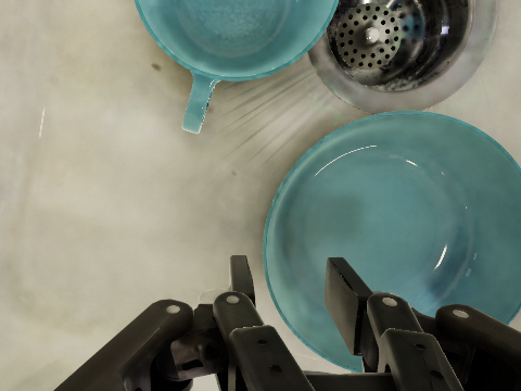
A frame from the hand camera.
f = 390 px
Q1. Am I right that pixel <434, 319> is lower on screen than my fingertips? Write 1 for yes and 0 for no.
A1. 1

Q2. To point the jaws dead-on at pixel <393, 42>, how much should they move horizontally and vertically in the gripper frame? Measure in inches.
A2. 3.9 inches right; 4.5 inches up

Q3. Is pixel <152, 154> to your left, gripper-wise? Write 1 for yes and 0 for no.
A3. 1

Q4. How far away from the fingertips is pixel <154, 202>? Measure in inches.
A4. 4.5 inches

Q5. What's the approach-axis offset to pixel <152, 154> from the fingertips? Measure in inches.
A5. 3.6 inches

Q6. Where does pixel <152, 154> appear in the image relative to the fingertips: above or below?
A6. above

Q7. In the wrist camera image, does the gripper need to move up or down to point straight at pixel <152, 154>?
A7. up

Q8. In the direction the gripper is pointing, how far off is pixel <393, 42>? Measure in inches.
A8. 5.7 inches

